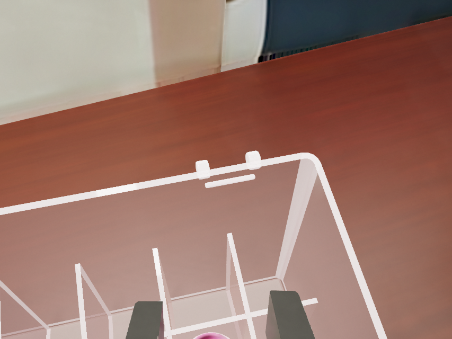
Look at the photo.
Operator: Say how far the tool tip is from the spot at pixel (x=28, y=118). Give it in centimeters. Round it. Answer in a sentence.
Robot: The spot at pixel (x=28, y=118) sits 23 cm from the gripper's fingertips.
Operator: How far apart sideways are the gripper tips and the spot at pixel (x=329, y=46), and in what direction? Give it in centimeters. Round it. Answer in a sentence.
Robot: The side-to-side move that centers the gripper on the spot at pixel (x=329, y=46) is 10 cm right.
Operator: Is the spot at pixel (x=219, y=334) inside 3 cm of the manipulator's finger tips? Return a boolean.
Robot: true
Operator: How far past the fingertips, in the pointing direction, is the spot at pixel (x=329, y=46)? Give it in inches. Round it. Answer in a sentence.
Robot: Looking down the gripper's axis, the fingertips are behind the spot at pixel (x=329, y=46) by 10 in.
